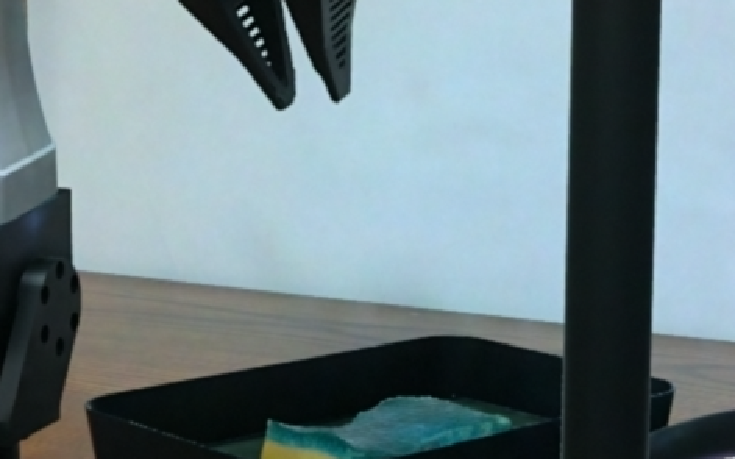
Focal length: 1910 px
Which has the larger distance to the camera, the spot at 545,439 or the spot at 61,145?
the spot at 61,145
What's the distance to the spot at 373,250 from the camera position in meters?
1.46 m
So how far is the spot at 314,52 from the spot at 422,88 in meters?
0.52 m
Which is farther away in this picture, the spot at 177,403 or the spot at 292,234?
the spot at 292,234
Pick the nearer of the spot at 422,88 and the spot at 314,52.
the spot at 314,52
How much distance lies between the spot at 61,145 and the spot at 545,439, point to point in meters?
0.76 m
